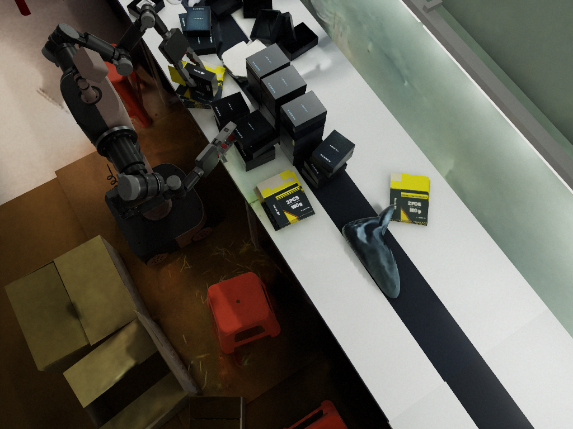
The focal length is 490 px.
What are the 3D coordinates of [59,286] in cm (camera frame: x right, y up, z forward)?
(-123.2, -39.3, 266.0)

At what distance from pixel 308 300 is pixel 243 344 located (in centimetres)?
47.2

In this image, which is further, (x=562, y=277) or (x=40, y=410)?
(x=40, y=410)

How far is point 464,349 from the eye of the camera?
2198 mm

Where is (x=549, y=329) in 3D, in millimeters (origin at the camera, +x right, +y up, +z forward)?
(1199, -525, 2238)

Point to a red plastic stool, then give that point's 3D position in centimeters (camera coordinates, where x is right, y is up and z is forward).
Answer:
[249,282], at (-19.2, -35.9, 257.1)

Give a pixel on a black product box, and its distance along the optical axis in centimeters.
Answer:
[257,129], 233.8 centimeters

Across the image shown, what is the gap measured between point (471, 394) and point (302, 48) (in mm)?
1937

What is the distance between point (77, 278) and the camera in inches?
105.50

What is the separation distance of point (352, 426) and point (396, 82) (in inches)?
74.46

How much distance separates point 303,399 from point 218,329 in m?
0.709

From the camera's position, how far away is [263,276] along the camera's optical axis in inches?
120.70

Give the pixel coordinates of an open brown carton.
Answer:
(116,372)

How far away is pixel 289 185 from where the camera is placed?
95.20 inches

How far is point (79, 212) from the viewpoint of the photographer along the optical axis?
10.483 ft

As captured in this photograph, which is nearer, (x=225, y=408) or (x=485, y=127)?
(x=485, y=127)

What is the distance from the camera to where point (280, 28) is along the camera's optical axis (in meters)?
2.757

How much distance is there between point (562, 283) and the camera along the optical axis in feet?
6.864

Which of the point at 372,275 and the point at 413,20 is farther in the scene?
the point at 372,275

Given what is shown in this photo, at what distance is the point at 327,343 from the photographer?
2.928 metres
